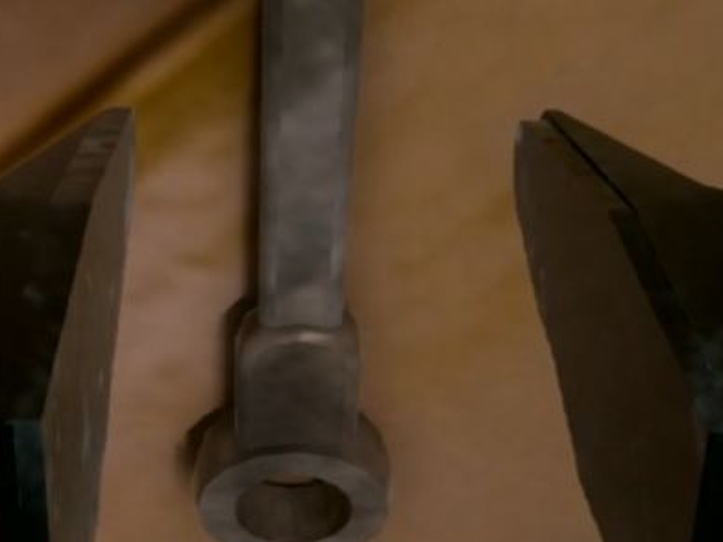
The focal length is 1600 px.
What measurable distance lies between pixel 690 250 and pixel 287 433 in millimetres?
118

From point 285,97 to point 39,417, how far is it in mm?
95

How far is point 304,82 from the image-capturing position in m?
0.168

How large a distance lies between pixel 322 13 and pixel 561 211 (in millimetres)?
53

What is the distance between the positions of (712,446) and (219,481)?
140mm

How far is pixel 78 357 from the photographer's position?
95mm

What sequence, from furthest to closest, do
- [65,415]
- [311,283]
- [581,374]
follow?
[311,283], [581,374], [65,415]

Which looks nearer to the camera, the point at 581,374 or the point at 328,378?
the point at 581,374

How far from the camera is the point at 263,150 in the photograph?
0.177m

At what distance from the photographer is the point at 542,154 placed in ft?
0.410

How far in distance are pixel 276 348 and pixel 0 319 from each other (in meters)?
0.110

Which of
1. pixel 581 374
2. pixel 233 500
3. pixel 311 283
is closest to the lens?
pixel 581 374

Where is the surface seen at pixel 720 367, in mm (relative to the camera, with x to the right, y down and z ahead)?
(19, 5, 85)

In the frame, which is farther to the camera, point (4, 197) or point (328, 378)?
point (328, 378)

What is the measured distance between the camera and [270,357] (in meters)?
0.199

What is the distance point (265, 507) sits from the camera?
0.751 ft

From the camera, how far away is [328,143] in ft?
0.574

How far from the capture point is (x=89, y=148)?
0.116m

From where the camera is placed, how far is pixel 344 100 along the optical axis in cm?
17.1

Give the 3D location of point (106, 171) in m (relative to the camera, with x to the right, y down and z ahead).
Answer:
(-0.018, -0.007, 0.110)

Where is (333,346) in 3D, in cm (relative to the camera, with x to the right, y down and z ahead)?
(-0.3, 0.9, 19.8)

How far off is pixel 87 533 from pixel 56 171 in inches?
1.04

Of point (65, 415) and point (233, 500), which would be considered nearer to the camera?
point (65, 415)
